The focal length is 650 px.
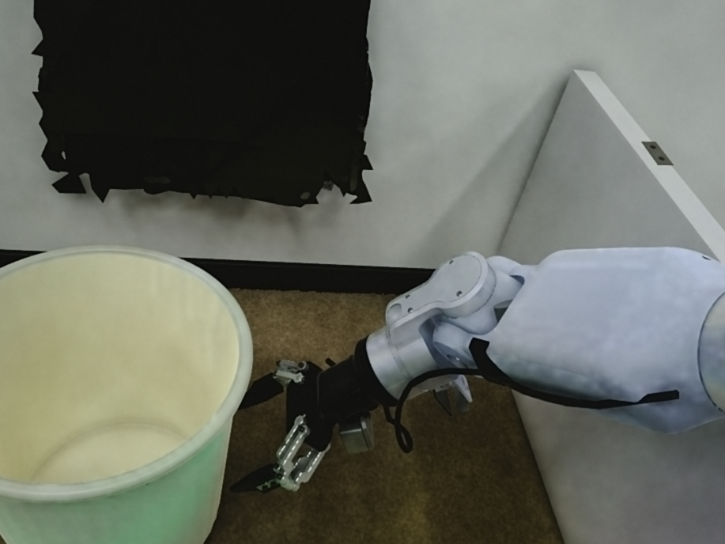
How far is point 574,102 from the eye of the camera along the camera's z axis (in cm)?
77.6

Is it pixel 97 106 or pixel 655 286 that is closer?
pixel 655 286

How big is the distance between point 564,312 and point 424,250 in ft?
1.876

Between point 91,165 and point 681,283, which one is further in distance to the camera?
point 91,165

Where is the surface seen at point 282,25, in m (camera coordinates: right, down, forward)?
(-0.078, -0.241, 0.637)

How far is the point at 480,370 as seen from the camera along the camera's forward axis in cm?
51.6

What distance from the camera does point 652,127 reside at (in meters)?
0.872

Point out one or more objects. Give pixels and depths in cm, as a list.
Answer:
- black ragged sheet (292, 86): 67.6 cm

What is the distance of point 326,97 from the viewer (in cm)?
68.7

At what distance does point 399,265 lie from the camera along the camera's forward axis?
3.265ft

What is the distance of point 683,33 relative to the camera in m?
0.784

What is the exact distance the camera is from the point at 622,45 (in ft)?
2.579

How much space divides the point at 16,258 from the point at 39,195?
114 mm

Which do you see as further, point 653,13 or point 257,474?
point 653,13

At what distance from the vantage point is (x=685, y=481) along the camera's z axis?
0.561 meters

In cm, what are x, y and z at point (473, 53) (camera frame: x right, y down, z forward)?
(13.2, -25.9, 77.2)

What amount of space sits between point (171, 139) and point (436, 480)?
508mm

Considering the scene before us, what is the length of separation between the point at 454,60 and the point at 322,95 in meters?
0.188
